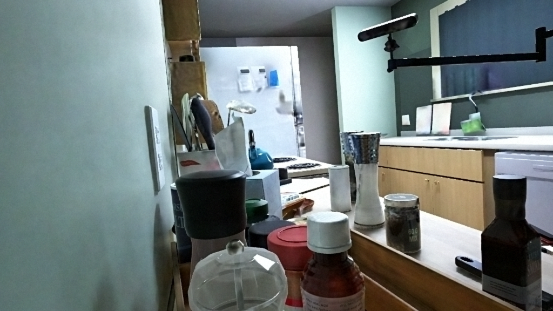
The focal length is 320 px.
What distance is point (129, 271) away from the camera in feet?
0.82

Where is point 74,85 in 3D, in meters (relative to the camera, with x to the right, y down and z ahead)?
(-0.113, -0.039, 0.178)

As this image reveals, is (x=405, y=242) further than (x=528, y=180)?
No

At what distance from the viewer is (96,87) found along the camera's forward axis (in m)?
0.22

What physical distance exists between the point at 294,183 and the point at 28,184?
3.496 ft

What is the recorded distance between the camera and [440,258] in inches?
18.78

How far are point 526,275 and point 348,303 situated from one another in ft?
0.69

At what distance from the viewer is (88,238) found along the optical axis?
176mm

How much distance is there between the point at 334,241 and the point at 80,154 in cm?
15.6

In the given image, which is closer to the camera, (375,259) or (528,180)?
(375,259)

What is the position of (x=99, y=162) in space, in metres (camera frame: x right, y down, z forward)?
(-0.116, 0.005, 0.208)

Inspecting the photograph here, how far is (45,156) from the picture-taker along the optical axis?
0.14 m

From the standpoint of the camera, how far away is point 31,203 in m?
0.12

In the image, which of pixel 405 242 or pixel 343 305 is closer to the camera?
pixel 343 305

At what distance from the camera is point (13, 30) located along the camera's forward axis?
0.399 feet

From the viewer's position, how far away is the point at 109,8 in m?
0.28

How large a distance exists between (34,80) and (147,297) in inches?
9.27
